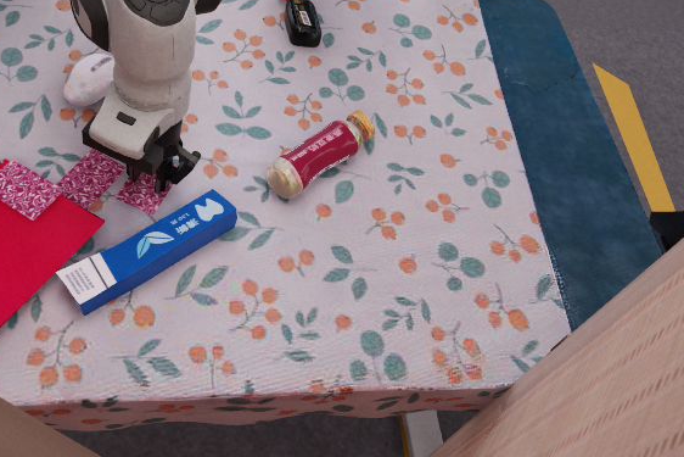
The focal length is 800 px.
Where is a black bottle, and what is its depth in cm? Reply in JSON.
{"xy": [298, 35], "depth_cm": 125.1}
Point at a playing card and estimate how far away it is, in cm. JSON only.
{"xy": [15, 190], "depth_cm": 102.2}
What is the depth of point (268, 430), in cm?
165.3
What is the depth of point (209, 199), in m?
1.04
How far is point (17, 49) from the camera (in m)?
1.18
